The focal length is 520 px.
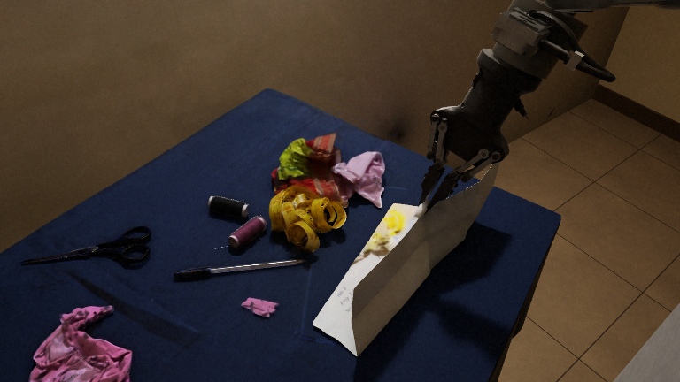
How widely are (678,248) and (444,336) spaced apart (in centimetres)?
167.2

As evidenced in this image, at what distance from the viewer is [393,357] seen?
0.59 meters

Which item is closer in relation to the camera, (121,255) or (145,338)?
(145,338)

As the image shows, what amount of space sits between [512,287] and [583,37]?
1.90m

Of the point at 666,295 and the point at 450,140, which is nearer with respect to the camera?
the point at 450,140

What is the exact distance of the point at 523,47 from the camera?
1.508ft

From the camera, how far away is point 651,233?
1.93m

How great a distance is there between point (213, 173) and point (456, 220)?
1.210 ft

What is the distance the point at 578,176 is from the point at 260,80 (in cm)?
151.4

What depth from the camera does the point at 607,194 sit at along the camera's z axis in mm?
2079

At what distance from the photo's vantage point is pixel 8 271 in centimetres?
62.7

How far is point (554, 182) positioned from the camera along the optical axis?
2108 mm

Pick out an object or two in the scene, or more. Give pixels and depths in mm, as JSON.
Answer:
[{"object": "pale pink crumpled cloth", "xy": [360, 177], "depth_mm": 772}, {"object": "black handled scissors", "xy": [120, 240], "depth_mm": 671}, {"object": "white paper", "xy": [392, 261], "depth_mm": 590}, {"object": "clear pen", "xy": [275, 264], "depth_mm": 668}, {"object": "yellow measuring tape", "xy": [297, 232], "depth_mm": 701}, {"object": "small pink scrap", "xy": [264, 309], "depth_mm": 621}]

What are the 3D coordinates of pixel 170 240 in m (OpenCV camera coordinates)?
(-0.223, 0.066, 0.690)

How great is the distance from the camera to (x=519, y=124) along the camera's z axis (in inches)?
88.67

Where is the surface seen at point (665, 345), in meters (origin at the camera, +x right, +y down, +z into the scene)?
(0.128, 0.061, 0.207)

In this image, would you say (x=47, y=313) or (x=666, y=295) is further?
(x=666, y=295)

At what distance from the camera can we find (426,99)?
168.8cm
